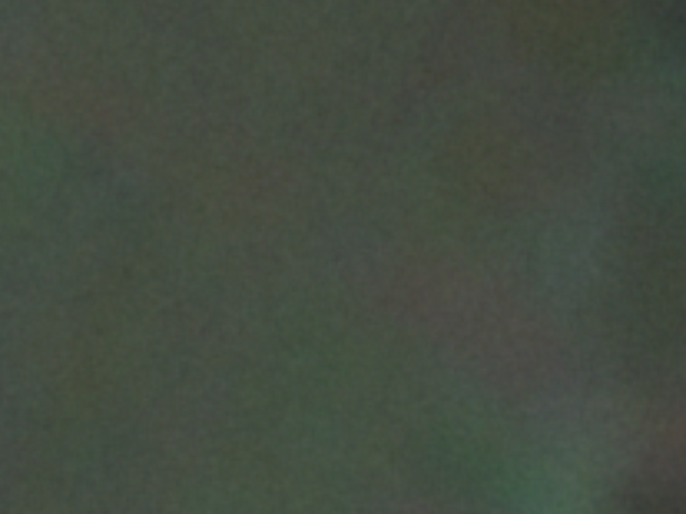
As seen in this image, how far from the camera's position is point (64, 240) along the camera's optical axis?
2.407ft

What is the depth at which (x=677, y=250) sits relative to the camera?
72.5cm

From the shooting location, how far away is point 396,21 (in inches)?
29.06

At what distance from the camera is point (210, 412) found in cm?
72.5

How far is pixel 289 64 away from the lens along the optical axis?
0.738 metres

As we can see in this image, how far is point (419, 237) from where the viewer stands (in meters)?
0.728

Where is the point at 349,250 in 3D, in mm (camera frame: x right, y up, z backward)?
(1, 1, -729)

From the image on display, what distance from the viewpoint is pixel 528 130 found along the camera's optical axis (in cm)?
73.1

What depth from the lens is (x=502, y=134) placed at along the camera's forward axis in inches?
28.80

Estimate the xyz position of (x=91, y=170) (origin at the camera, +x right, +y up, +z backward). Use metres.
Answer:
(-0.030, 0.010, -0.736)

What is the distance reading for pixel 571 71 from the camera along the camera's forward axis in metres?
0.733

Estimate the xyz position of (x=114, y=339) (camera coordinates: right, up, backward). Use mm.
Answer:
(-27, -10, -729)
